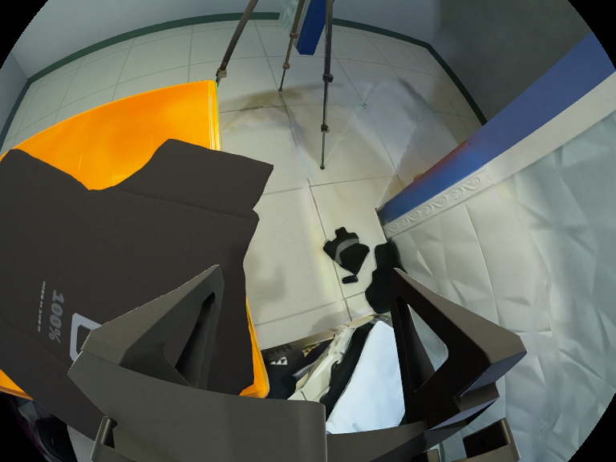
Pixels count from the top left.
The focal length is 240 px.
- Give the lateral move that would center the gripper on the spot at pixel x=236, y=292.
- 80 mm left
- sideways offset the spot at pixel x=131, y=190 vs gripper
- 235 mm left
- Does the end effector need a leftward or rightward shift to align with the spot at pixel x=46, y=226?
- left
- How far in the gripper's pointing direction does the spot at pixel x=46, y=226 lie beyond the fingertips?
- around 88 mm
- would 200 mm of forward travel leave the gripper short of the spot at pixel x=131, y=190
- no
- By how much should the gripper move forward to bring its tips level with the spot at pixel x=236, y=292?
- around 91 mm
